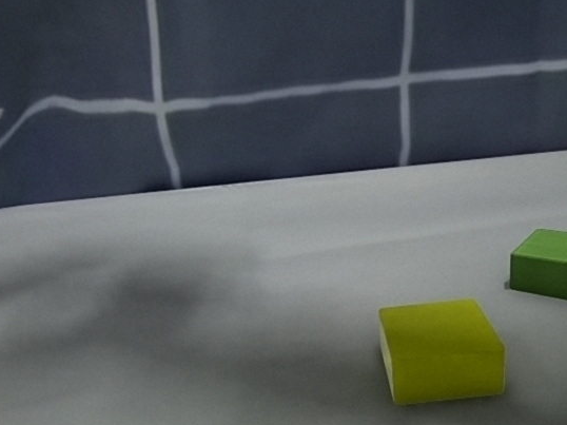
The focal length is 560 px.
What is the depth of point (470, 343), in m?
0.148
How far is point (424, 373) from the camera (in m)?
0.146
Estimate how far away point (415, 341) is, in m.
0.152
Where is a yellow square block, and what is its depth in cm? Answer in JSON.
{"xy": [454, 343], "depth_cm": 14.9}
